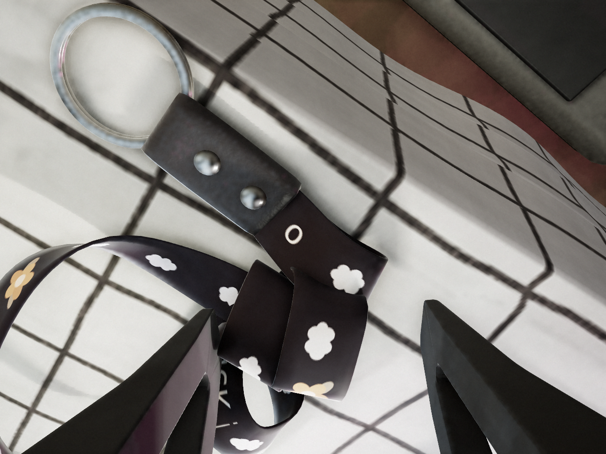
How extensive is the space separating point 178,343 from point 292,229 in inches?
1.38

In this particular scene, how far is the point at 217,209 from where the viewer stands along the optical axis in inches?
4.44

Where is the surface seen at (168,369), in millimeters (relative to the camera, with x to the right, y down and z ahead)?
(-23, 24, 84)

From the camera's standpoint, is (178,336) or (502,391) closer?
(502,391)

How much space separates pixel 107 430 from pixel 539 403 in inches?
2.35

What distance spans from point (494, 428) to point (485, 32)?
60.4cm

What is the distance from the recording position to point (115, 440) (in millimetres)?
65

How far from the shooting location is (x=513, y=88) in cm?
62.8

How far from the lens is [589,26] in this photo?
1.832ft

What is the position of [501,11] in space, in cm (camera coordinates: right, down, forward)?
(22.8, -24.8, 56.2)

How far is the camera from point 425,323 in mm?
111

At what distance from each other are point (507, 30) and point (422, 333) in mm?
564

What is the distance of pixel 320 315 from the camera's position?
0.337 feet

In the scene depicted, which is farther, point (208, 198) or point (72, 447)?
point (208, 198)

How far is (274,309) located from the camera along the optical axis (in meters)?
0.108

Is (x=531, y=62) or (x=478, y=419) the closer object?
(x=478, y=419)

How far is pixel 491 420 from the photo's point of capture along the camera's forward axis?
0.073 metres
